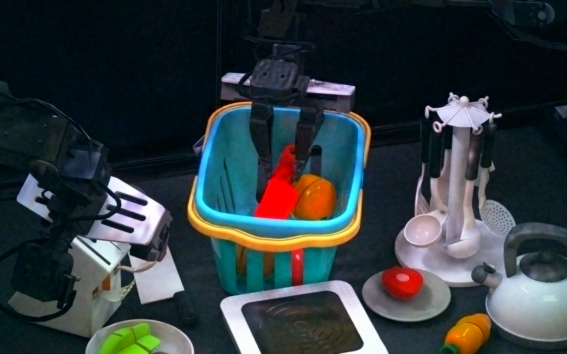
From the camera's viewpoint, the farther of the toy serving spoon near x=456, y=249 and the spot at pixel x=58, y=272 is the toy serving spoon near x=456, y=249.
Seen from the camera, the red strawberry near x=401, y=284 lies at a depth of 8 ft.
The camera is separated from the toy ladle near x=420, y=232 by 8 ft.
